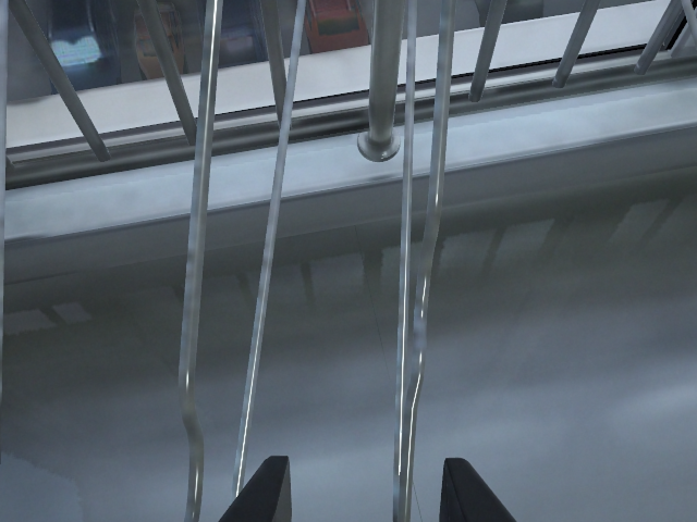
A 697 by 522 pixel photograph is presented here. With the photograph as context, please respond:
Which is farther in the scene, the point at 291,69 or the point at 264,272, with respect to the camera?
the point at 291,69

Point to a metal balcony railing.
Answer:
(115, 161)

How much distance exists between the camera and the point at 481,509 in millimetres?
88

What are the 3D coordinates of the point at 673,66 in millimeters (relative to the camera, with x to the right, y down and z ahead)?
(495, -296, 1124)

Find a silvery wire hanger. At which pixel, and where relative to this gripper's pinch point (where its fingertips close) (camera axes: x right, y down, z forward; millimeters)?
[191,276], offset (-28, -31, 10)

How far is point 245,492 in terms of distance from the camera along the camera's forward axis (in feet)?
0.302

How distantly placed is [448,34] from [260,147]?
0.985 m

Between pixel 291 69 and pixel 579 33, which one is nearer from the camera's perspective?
pixel 291 69

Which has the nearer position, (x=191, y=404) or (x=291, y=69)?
(x=191, y=404)

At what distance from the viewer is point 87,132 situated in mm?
983

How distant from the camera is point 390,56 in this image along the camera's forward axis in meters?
0.950

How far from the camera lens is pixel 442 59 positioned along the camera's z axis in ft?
0.433

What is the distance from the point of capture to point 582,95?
113.8 cm

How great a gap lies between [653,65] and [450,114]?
0.315 metres

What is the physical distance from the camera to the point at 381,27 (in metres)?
0.904

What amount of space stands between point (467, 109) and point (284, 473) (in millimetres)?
1065

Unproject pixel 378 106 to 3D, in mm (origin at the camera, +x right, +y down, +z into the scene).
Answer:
(43, -221, 1048)

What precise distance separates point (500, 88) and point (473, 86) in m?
0.056

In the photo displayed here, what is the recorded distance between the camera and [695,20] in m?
0.238
